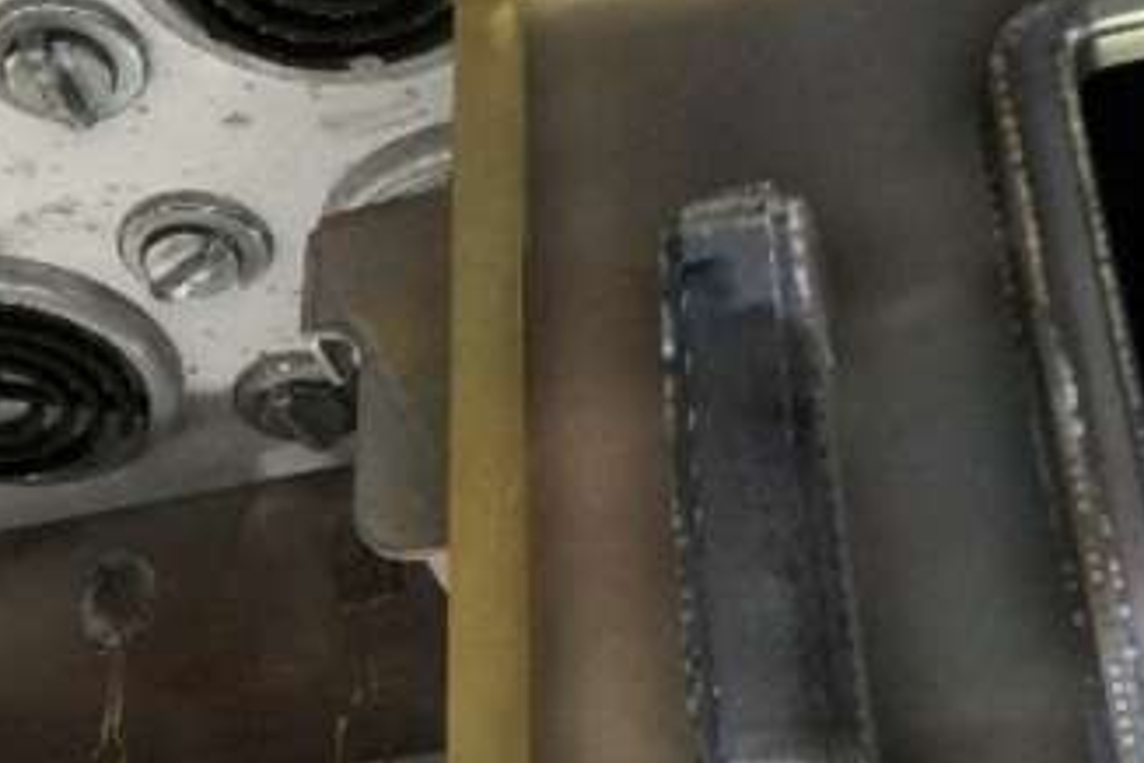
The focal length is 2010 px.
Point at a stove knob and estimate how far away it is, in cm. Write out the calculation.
Position in the image: (288, 404)
Endpoints: (259, 392), (342, 427)
Apparent size = √((342 − 259)² + (427 − 392)²) = 90 px
True size ≈ 3.5 cm
Distance from the camera = focal length × true size / apparent size = 2010 × 3.5 / 90 = 78.2 cm
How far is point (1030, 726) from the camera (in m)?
0.25
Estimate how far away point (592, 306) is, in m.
0.31
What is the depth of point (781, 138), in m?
0.32
